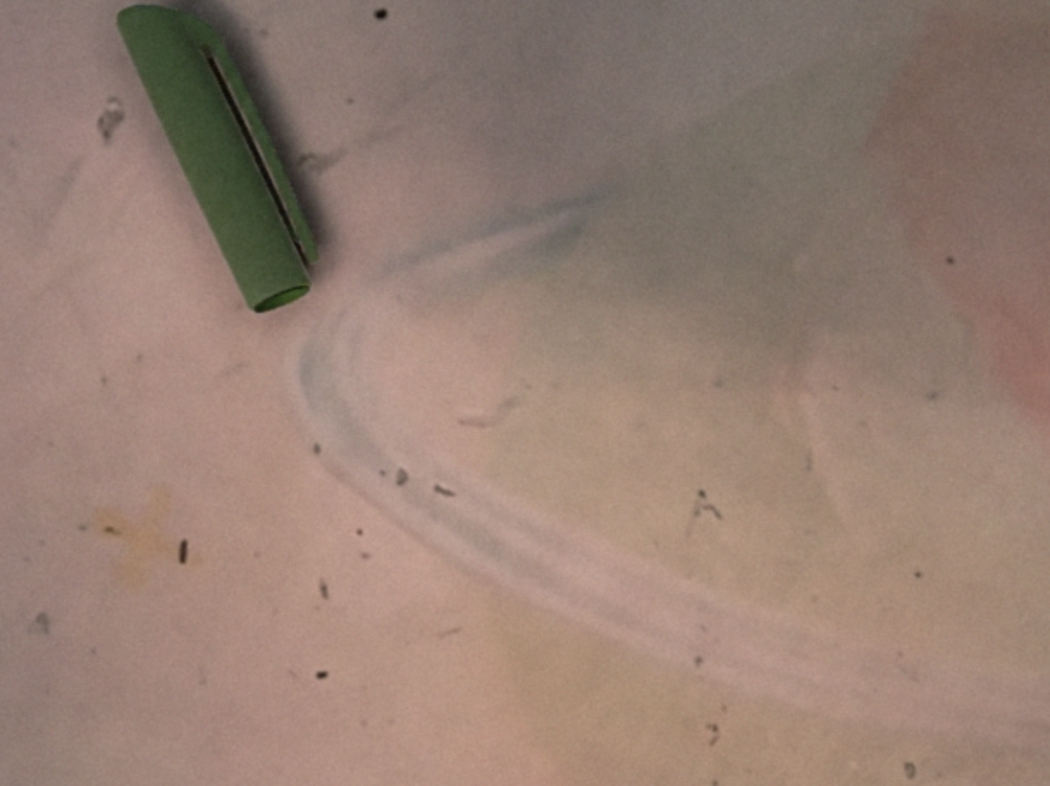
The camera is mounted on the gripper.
Need the green pen cap's length. No need to be exact. 0.06 metres
Let's figure out how wide the green pen cap is. No need to be exact. 0.02 metres
What is the distance between the camera and the green pen cap? No need to be exact. 0.15 metres
